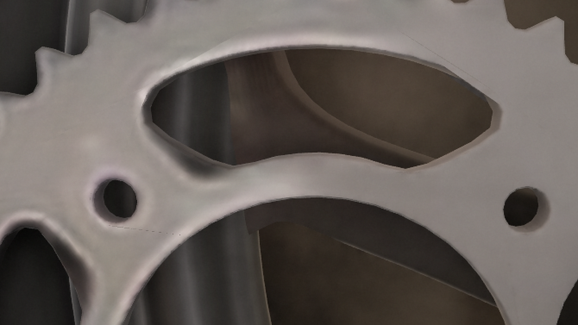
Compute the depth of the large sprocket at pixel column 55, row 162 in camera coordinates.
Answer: about 10.9 centimetres
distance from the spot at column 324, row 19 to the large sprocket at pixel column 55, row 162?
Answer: about 5.6 centimetres
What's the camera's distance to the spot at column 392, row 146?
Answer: about 14.0 centimetres
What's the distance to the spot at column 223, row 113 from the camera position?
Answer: about 13.7 centimetres
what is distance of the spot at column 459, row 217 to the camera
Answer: about 10.6 centimetres
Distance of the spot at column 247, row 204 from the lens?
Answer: about 10.8 centimetres
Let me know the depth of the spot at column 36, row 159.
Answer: about 10.9 centimetres
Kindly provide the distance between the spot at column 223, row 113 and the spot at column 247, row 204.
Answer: about 3.5 centimetres
